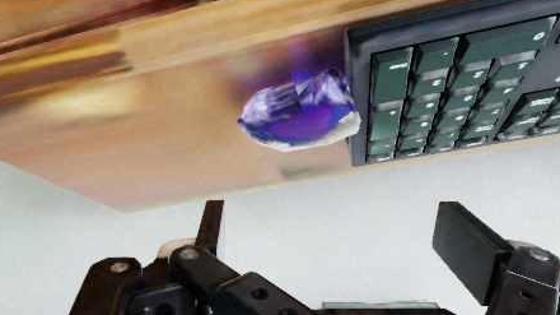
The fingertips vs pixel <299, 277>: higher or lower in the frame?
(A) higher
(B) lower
A

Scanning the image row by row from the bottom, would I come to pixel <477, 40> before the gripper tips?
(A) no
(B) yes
A

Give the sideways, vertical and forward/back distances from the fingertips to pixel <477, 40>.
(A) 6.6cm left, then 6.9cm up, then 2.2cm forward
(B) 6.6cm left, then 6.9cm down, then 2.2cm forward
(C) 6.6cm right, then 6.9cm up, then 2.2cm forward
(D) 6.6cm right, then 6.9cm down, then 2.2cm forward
C

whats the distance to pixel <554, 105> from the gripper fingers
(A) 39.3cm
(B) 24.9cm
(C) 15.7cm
C

